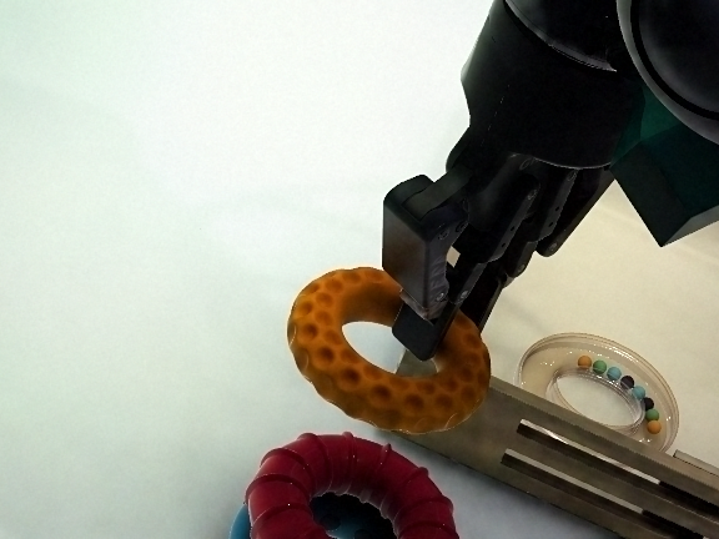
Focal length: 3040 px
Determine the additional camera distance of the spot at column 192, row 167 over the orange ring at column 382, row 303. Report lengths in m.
It's 0.25 m farther away.
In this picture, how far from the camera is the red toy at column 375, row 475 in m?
About 1.33 m.
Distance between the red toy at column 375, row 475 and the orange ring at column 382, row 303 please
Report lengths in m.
Around 0.09 m.
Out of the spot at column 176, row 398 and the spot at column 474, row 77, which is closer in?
The nearer one is the spot at column 474, row 77.
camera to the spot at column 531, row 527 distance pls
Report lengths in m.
Depth: 1.42 m.
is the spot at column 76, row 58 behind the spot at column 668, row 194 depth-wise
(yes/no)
Yes.
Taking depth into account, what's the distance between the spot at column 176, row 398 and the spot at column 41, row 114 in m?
Looks like 0.20 m.
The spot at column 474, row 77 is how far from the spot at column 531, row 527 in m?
Looks like 0.30 m.
